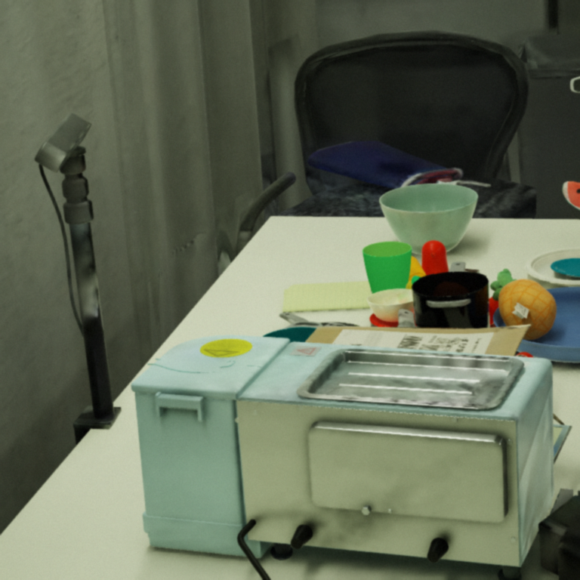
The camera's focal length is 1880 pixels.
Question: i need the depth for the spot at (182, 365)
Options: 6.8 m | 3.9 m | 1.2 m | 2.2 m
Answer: 2.2 m

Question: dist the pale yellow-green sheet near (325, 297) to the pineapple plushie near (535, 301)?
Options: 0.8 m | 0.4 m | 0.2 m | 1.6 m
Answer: 0.4 m

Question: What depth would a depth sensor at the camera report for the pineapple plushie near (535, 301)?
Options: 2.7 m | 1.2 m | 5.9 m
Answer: 2.7 m

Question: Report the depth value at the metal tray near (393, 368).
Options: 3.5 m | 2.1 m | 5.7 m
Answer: 2.1 m

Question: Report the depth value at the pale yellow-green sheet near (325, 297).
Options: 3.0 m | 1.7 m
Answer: 3.0 m

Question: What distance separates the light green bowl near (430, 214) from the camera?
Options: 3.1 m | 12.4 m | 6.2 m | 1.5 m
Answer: 3.1 m

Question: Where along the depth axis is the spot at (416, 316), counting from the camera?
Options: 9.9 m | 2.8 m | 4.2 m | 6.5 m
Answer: 2.8 m

